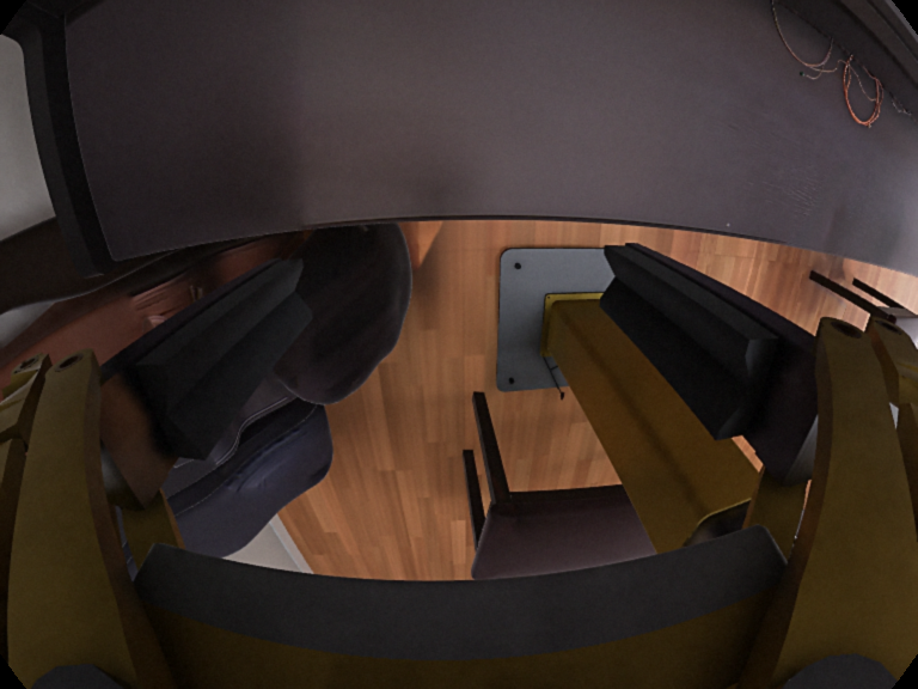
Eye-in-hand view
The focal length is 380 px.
- the spot at (x=71, y=199) left or right of hand: Left
- the spot at (x=67, y=203) lateral offset from jaws: Left: 26.2 centimetres
- the spot at (x=67, y=203) depth from viewpoint: 14.6 centimetres
- Image vertical correction to aim the gripper at the spot at (x=67, y=203): Up
